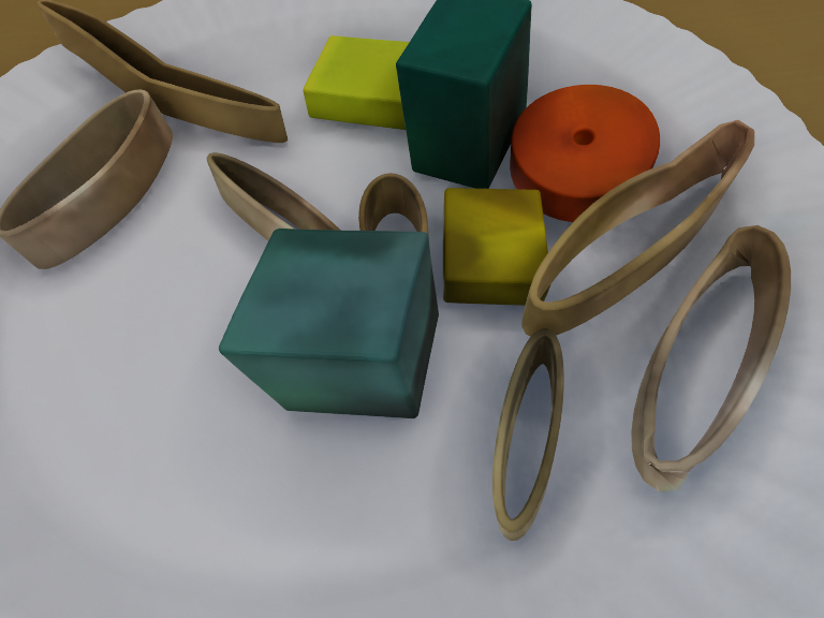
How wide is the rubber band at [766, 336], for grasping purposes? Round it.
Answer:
Around 2 cm, I'd say.
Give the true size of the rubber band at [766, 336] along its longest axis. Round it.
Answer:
Approximately 5 cm.
